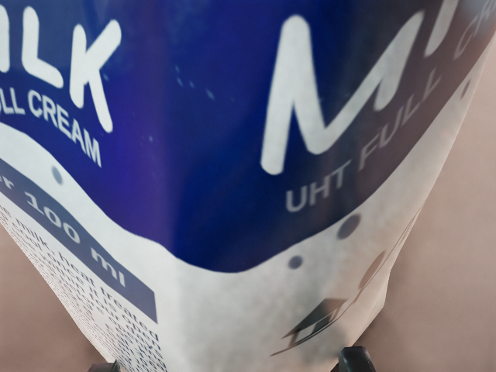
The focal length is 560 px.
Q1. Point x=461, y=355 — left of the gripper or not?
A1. no

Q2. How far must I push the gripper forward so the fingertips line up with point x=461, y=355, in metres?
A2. 0.018 metres

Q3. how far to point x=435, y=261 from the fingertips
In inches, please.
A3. 3.4 inches

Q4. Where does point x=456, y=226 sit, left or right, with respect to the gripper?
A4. right

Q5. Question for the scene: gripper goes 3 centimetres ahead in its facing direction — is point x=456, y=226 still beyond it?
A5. yes

